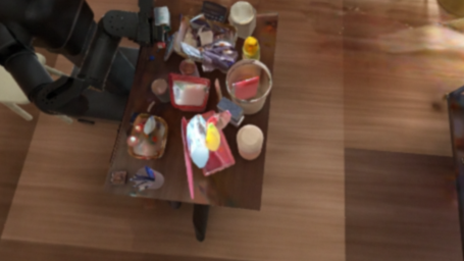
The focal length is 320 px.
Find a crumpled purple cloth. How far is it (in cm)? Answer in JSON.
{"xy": [218, 51], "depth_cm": 133.1}
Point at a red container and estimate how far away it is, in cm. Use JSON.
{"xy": [197, 89], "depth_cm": 128.3}
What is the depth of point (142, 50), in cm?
145.2
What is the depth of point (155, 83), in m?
1.277
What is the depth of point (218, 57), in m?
1.310
